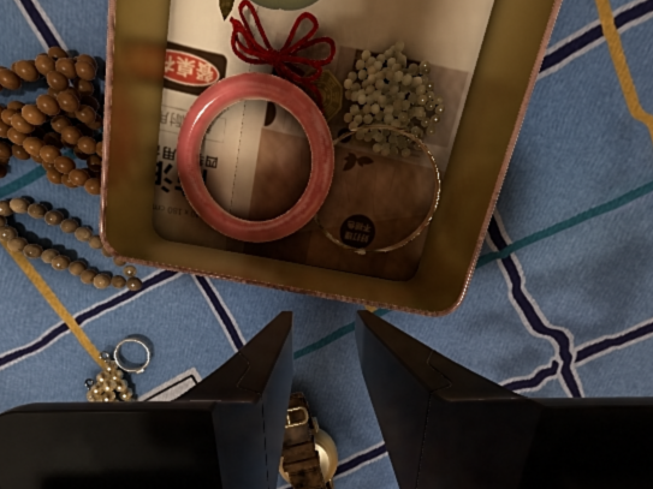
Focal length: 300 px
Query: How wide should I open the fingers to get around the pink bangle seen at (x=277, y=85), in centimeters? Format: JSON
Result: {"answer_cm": 7.6}
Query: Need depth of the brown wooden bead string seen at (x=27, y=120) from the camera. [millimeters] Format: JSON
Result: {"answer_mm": 131}
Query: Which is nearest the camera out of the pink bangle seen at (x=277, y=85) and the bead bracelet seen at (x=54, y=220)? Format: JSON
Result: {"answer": "pink bangle"}
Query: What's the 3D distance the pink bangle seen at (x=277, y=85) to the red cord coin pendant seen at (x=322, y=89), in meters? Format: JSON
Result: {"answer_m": 0.027}
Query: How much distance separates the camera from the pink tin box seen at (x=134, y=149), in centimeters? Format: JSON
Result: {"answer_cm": 13.4}
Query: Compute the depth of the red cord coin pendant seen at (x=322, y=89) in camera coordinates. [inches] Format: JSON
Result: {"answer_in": 5.9}
